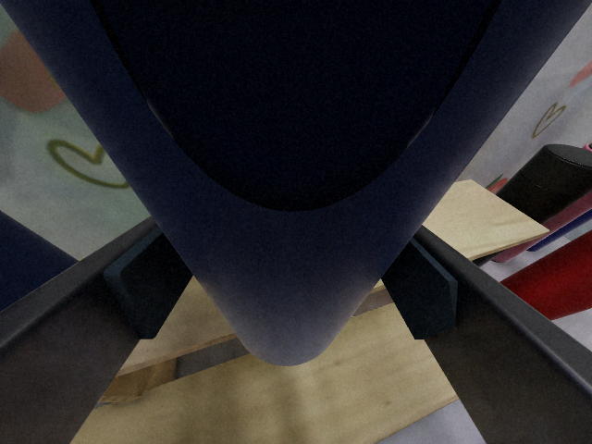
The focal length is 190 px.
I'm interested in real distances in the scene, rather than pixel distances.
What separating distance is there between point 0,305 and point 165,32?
0.469 feet

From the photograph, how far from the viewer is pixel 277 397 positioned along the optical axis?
0.619 feet

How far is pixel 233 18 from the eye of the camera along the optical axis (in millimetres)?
14

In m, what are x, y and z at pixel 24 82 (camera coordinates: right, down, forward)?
(-0.176, -0.090, 0.126)

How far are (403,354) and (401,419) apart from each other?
0.180 ft

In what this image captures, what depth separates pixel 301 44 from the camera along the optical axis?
0.015 m

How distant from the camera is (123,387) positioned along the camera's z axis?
0.540ft

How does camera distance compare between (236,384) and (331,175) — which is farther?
(236,384)

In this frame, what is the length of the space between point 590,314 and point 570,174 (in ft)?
1.000

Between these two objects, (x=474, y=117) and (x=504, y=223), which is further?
(x=504, y=223)

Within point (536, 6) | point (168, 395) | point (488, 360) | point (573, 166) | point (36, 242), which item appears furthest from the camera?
point (573, 166)

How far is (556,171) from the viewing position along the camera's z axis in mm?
219

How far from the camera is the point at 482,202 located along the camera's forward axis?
0.777ft

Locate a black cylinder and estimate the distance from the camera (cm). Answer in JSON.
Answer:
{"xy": [548, 171], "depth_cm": 22.5}

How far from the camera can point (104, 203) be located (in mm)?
196

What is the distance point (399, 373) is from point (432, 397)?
3.3 centimetres

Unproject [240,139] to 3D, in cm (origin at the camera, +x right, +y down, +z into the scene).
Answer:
(-0.6, -0.9, 2.1)

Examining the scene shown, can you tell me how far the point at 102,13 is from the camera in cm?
3.2
